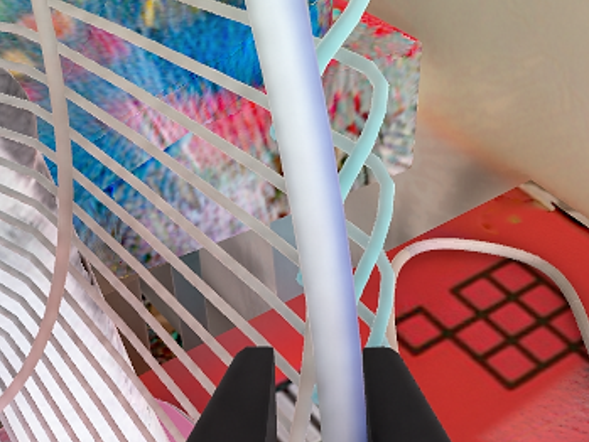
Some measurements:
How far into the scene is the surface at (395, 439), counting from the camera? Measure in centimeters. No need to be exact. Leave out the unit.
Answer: 8
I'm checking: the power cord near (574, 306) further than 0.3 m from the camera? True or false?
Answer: True
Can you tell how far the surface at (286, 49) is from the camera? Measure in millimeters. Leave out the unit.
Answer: 63
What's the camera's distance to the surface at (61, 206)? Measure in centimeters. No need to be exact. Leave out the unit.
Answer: 17
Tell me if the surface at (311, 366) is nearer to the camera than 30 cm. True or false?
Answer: True
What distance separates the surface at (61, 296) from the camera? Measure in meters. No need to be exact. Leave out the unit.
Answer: 0.19
